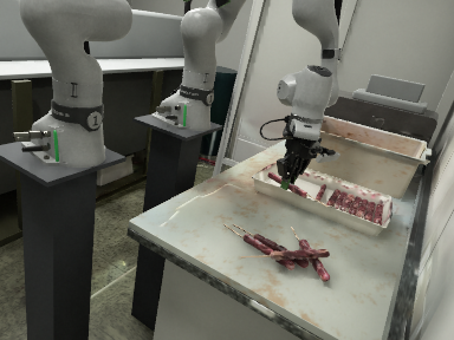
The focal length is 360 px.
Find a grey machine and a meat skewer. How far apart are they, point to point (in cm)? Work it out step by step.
Grey machine: pixel (417, 122), depth ≈ 151.9 cm
Meat skewer: pixel (318, 268), depth ≈ 84.3 cm
Gap in the image plane ≈ 81.0 cm
Depth gap = 151.9 - 84.3 = 67.6 cm
Distance = √(gap in the image plane² + depth gap²) = √(81.0² + 67.6²) = 105.5 cm
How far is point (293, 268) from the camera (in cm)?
84.1
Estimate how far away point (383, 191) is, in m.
1.352
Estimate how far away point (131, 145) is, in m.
2.760
